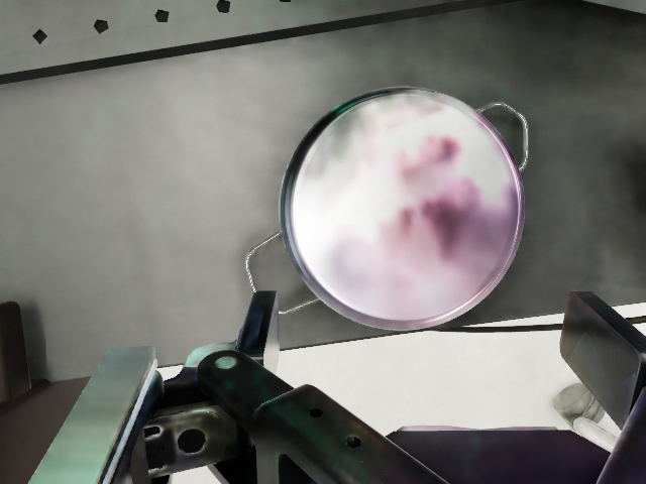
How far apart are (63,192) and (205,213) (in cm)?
6.3

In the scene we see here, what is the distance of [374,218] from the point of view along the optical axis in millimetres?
179

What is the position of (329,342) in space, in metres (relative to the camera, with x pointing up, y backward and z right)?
(-0.045, -0.234, 0.003)

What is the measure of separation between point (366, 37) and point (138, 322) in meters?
0.160

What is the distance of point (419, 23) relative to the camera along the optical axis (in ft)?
0.739

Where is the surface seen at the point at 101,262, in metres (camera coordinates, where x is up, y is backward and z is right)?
(-0.009, -0.232, -0.098)

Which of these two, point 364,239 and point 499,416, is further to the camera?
point 499,416

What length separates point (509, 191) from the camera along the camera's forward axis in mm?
178

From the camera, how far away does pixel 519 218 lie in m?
0.178

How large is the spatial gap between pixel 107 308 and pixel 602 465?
0.673ft

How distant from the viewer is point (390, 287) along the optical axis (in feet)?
0.591

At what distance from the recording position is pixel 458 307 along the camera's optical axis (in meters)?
0.180

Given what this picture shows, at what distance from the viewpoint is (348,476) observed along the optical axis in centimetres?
7.5

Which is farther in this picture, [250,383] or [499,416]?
[499,416]

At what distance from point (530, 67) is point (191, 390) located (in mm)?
197

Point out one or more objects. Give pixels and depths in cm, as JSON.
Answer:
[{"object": "metal pot", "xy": [429, 239], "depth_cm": 17.9}]

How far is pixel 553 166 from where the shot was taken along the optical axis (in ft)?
0.750

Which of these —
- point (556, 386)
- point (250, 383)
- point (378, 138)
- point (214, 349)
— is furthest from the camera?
point (556, 386)
